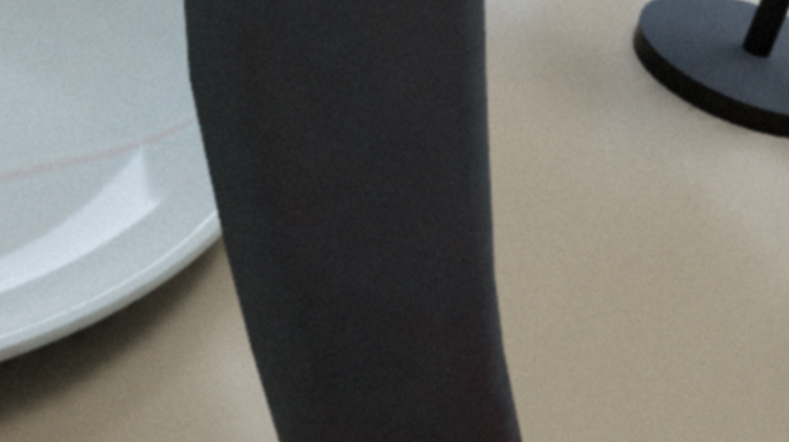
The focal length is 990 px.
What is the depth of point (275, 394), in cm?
6.4
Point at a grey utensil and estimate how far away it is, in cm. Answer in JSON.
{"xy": [307, 80], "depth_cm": 5.0}
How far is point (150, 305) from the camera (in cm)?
23.1
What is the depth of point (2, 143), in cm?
26.0
